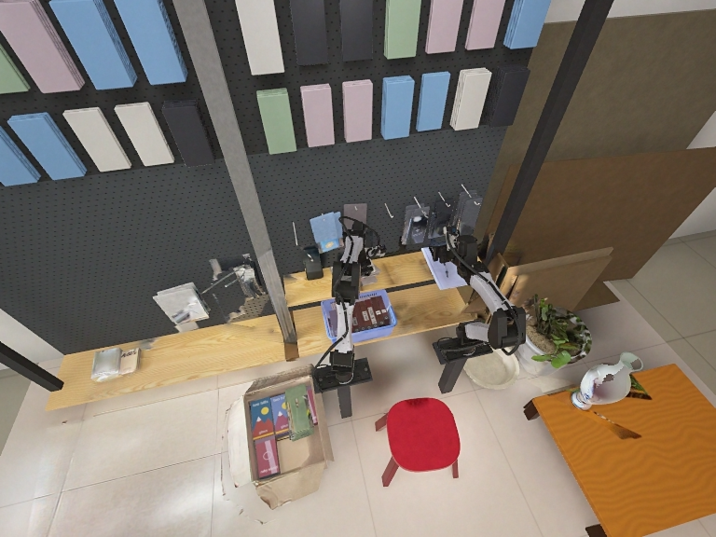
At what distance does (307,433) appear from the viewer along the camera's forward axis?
151.6 cm

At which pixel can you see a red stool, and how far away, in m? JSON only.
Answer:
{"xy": [414, 437], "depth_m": 1.302}

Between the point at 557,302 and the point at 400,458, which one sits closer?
the point at 400,458

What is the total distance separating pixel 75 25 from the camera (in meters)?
0.767

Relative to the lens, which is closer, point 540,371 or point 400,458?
point 400,458

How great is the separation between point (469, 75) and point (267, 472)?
1666 millimetres

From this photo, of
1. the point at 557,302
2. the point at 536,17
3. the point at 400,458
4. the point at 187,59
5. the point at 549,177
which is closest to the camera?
the point at 187,59

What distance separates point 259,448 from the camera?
149.8cm

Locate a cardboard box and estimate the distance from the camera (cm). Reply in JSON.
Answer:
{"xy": [316, 453], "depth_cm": 151.3}

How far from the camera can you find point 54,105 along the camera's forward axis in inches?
36.29

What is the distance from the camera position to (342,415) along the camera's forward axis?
5.171ft

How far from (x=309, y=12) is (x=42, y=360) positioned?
7.024ft

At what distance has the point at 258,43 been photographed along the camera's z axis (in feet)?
2.851

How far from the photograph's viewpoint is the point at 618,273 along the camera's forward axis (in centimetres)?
210.1

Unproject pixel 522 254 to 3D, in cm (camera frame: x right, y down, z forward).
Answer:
(88.2, -7.7, 183.9)

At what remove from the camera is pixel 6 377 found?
177.2cm

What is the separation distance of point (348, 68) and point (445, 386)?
1363 millimetres

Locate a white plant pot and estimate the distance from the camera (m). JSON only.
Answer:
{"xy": [571, 337], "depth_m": 1.642}

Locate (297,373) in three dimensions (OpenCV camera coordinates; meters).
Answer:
(-0.293, 0.512, 1.674)

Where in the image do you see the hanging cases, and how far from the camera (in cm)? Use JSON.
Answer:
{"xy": [465, 216], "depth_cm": 143.3}

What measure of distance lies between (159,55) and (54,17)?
0.232m

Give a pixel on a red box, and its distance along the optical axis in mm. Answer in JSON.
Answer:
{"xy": [268, 459], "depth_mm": 1471}
